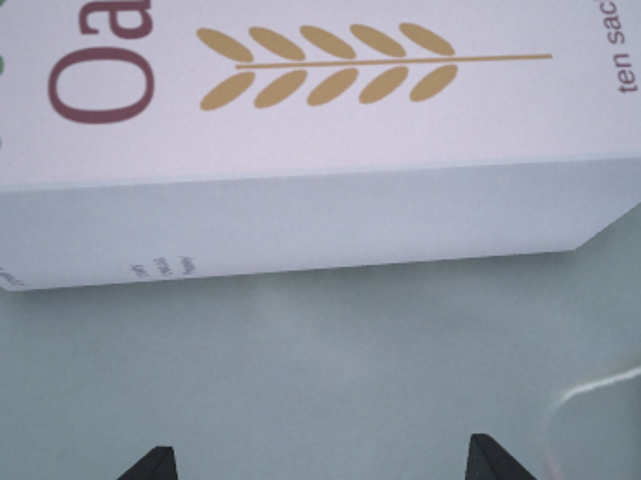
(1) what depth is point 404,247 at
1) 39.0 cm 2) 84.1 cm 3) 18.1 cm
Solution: 3) 18.1 cm
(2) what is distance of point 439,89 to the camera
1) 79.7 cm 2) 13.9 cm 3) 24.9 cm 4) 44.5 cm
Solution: 2) 13.9 cm
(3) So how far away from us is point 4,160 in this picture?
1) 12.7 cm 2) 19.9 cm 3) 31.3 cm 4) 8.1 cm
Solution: 1) 12.7 cm
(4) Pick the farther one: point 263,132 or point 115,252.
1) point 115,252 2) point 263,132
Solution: 1) point 115,252
